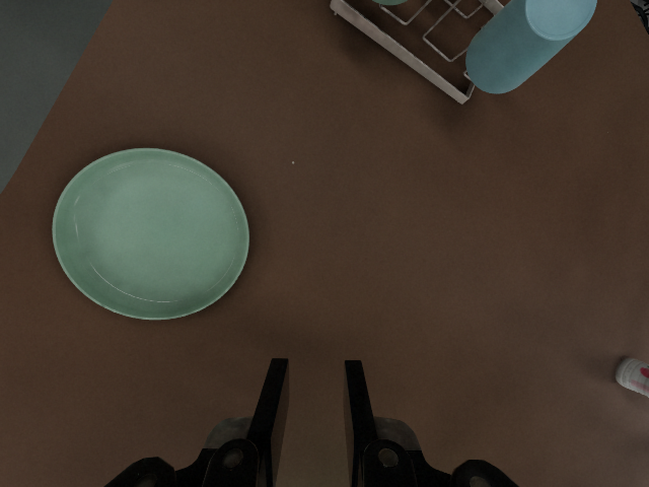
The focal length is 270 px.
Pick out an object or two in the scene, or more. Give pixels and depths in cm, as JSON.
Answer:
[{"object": "cup rack", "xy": [371, 31], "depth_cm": 32.5}]

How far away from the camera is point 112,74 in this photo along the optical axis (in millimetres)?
269

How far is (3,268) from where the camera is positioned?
0.267 m

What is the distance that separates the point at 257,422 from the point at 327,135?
322 mm

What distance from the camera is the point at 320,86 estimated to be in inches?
12.91

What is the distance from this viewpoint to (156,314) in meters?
0.297

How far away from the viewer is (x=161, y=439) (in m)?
0.335

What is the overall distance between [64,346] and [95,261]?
0.102 metres

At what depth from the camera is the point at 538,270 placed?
481mm

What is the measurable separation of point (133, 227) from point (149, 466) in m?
0.289

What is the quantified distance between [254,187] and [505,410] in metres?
0.608

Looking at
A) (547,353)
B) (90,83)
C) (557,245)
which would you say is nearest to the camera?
(90,83)

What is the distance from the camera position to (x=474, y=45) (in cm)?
28.2

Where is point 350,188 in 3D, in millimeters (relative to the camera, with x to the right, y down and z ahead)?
(35, -74, 358)

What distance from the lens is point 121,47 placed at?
10.55 inches

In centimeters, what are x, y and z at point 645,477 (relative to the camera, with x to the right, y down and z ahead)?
(84.6, 61.6, 70.4)

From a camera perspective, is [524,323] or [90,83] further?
[524,323]

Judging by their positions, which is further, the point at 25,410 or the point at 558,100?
the point at 558,100
